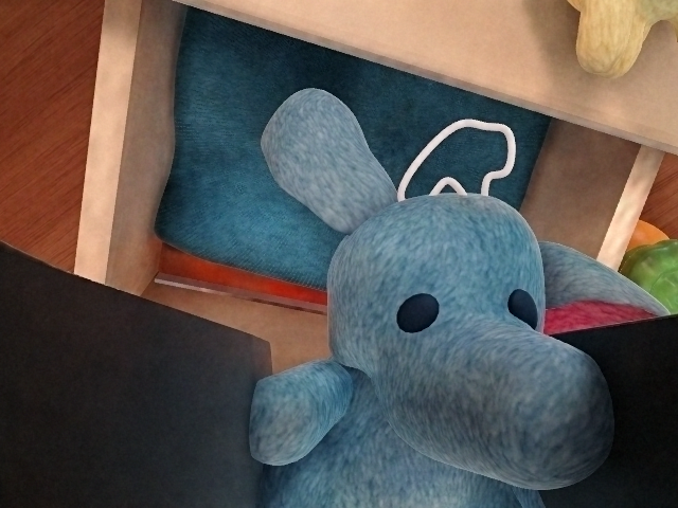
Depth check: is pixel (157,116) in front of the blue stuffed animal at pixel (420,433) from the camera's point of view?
Nope.
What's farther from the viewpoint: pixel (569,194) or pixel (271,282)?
Pixel (271,282).
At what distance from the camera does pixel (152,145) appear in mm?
123 mm.
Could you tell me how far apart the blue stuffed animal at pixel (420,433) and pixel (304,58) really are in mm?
99 mm.
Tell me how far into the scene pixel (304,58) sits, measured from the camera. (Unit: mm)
133 mm.
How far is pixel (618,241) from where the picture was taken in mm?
115 mm.
